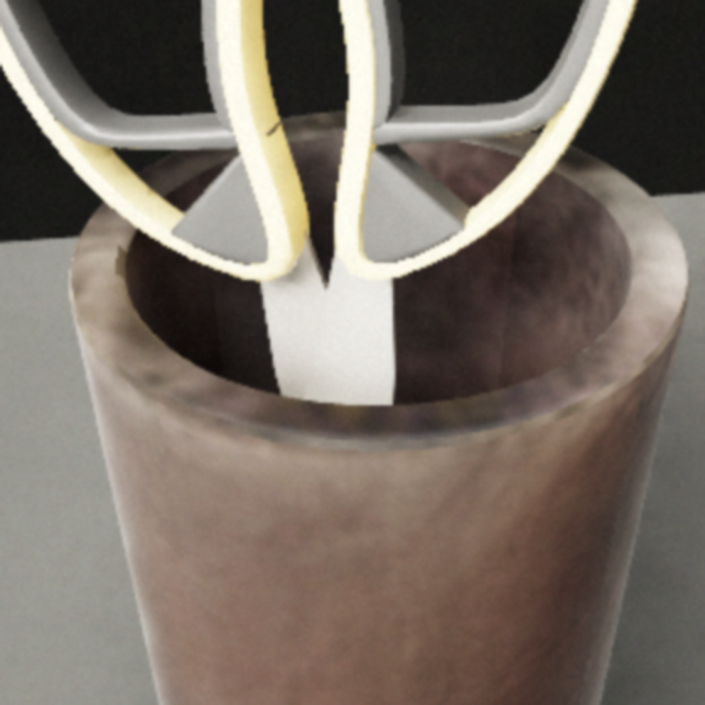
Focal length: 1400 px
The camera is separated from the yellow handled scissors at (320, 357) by 7.5 inches.
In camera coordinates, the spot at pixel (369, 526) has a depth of 6.3 inches.
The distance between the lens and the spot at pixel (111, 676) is 10.5 inches.
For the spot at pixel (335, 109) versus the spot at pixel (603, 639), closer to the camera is the spot at pixel (603, 639).
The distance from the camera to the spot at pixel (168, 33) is 28.0 inches.
